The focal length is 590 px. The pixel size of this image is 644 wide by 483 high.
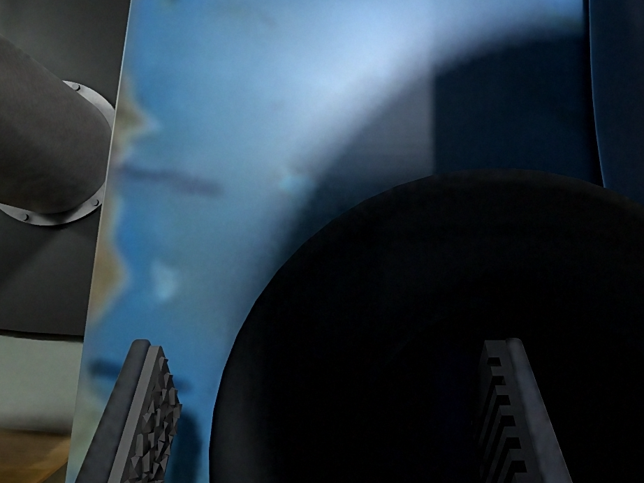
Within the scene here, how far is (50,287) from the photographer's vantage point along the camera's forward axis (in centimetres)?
84.8

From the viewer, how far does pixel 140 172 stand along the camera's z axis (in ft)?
0.654

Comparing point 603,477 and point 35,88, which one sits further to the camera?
point 35,88

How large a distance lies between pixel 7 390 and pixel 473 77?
897mm

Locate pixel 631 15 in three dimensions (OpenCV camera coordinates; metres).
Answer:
(0.097, -0.071, 0.178)

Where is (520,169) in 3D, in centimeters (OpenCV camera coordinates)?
(4.2, -1.5, 12.2)

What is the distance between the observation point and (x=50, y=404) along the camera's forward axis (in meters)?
0.883

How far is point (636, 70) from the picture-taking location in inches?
6.91

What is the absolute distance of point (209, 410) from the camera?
0.192m

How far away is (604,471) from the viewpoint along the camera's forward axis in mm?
142

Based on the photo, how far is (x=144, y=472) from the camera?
0.109m

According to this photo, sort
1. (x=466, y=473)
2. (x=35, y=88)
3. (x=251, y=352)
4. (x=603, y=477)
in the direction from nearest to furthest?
(x=251, y=352)
(x=603, y=477)
(x=466, y=473)
(x=35, y=88)

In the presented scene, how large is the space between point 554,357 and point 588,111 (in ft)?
0.282

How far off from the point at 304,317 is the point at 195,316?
8.8cm

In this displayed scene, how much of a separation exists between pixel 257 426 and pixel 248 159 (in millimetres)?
106

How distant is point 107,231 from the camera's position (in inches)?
7.79

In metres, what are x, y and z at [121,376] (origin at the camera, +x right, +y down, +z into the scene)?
(-0.037, 0.025, 0.111)

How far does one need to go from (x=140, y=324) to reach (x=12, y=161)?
52.6cm

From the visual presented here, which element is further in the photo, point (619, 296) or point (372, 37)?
point (372, 37)

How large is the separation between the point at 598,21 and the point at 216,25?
0.428 feet

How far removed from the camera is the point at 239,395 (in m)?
0.115

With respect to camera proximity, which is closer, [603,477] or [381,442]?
[603,477]

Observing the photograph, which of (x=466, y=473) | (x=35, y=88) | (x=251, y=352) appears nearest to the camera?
(x=251, y=352)
